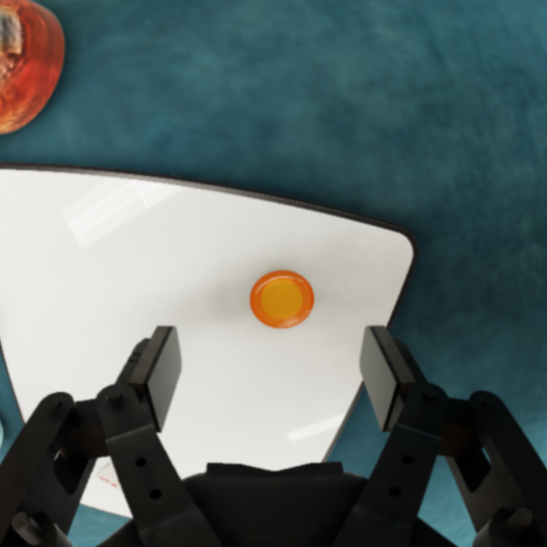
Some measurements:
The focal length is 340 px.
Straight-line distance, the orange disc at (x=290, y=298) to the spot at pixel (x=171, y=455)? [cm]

14.6

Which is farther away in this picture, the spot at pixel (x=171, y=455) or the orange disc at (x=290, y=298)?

spot at pixel (x=171, y=455)

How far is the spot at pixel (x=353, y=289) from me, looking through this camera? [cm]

15.7

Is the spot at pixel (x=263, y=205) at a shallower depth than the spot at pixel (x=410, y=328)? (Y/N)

Y

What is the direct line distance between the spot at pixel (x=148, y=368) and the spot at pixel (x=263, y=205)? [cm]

8.0

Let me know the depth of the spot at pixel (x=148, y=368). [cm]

9.8

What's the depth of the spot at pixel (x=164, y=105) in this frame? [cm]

12.8

